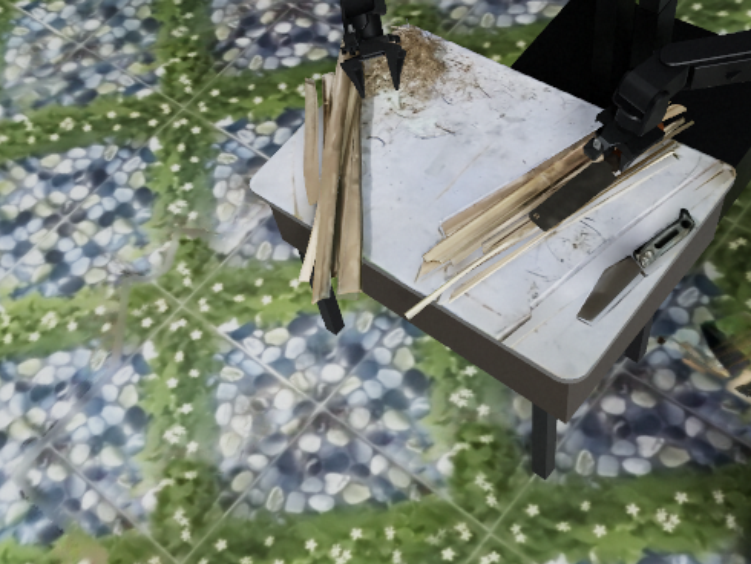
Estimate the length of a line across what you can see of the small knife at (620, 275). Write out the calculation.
Actual span ≈ 27.9 cm
Edges: (576, 315), (689, 213)
Span in the image = √((689 − 576)² + (315 − 213)²) = 152 px
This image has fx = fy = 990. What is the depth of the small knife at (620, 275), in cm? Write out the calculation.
Depth = focal length × actual span / span in the image = 990 × 27.9 / 152 = 181.7 cm
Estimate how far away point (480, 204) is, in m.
1.860
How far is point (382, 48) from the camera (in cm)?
185.6
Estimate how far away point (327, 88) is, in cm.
207.4
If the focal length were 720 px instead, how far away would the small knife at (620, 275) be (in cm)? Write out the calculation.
Depth = focal length × actual span / span in the image = 720 × 27.9 / 152 = 132.2 cm
